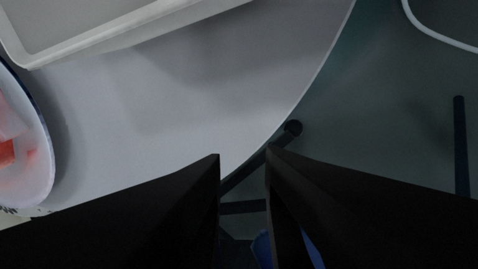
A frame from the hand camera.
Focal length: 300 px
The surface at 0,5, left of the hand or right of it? Left
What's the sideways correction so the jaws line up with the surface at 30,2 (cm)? 7.8 centimetres to the left
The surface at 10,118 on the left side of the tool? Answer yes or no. Yes
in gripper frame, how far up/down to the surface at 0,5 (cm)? 4.8 centimetres up
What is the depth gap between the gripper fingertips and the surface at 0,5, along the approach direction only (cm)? 3.9 centimetres
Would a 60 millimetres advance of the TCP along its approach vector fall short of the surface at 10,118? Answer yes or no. Yes
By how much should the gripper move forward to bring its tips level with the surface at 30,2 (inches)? 1.4 inches
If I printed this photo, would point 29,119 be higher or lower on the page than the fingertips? Higher
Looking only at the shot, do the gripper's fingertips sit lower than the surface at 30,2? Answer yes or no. Yes
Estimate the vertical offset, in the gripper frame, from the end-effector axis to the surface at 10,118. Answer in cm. 3.1 centimetres down
